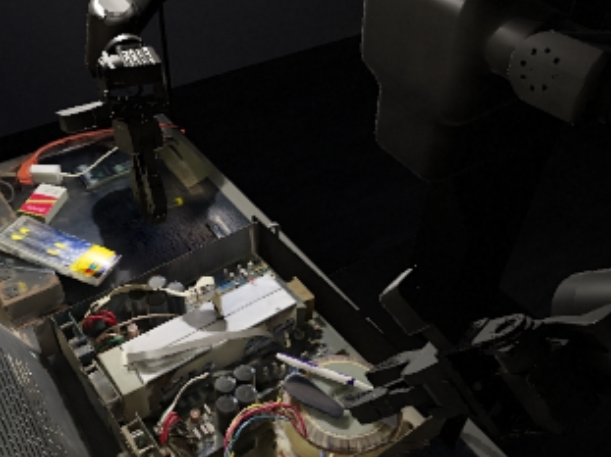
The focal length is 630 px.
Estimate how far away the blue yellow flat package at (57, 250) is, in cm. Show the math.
True size ≈ 20.2 cm
Edge pixels: (5, 229), (110, 272)
Size in pixels = √((110 − 5)² + (272 − 229)²) = 113 px
Depth = focal length × true size ÷ size in pixels = 630 × 20.2 ÷ 113 = 112.6 cm
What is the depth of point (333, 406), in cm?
81.6
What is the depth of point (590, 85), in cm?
72.1
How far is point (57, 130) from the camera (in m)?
2.857
